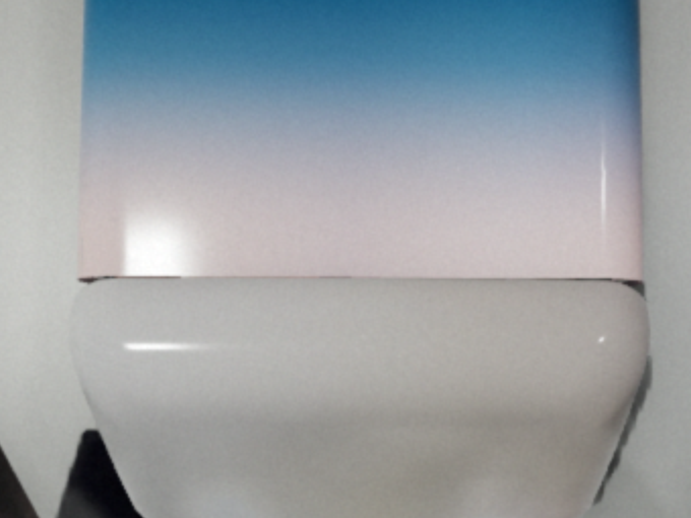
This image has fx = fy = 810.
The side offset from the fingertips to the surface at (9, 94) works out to 2.1 inches to the left.
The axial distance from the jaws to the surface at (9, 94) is 1.5 inches.
